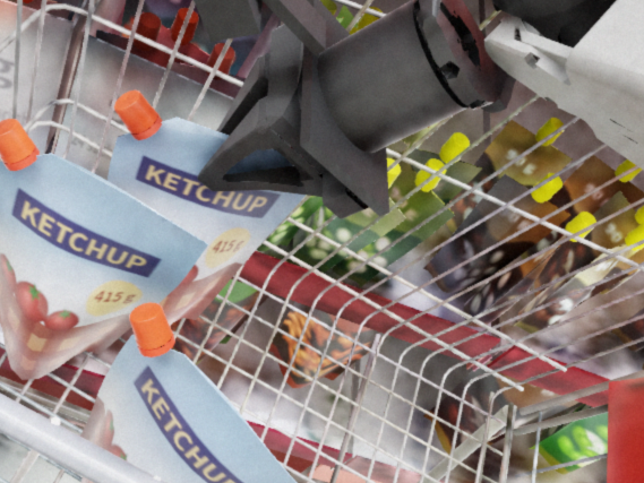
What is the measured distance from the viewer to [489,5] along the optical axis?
111.2 centimetres

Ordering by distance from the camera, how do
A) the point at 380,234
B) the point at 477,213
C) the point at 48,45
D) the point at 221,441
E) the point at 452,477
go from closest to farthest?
the point at 221,441, the point at 48,45, the point at 380,234, the point at 477,213, the point at 452,477

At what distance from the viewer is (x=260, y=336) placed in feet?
3.351

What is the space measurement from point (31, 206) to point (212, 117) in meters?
0.195

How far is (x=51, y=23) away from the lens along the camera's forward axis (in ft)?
1.737

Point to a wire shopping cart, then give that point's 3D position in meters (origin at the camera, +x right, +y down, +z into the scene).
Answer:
(642, 480), at (0.216, 0.161, 0.527)

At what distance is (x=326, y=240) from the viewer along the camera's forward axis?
2.021ft

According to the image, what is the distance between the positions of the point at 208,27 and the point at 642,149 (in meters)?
0.183

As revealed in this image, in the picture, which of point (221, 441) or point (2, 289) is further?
point (2, 289)

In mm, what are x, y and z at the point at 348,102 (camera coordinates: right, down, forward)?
(12, -65, 365)

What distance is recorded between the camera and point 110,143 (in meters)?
0.613

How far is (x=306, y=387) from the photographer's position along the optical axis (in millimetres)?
1008

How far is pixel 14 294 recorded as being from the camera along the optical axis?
0.449 metres

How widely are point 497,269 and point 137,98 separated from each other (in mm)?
439

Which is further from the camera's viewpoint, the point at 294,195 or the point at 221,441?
the point at 294,195

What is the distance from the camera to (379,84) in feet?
1.168

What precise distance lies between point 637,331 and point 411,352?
37.2 centimetres

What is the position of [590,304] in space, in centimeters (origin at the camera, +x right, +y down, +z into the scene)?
(28.8, 6.8, 83.9)
